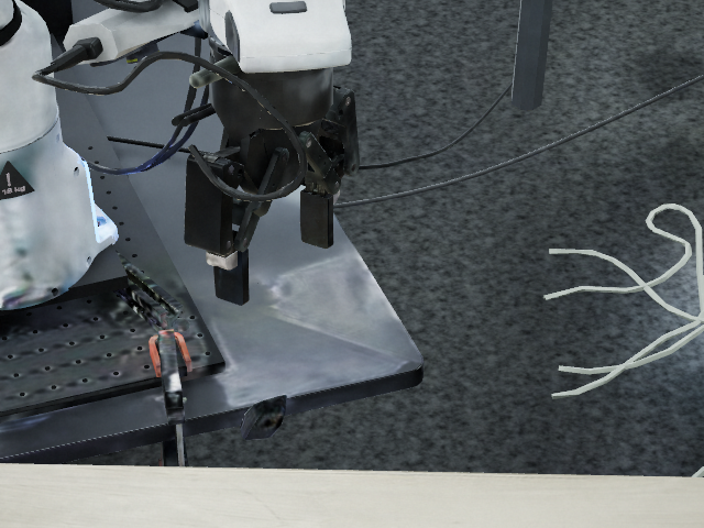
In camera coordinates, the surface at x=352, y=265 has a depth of 2.0 metres.
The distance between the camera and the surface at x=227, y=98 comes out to 1.4 metres.
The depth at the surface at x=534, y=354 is 3.1 metres.
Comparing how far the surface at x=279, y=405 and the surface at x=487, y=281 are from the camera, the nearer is the surface at x=279, y=405.
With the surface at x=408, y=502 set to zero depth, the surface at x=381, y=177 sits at 1.8 metres.
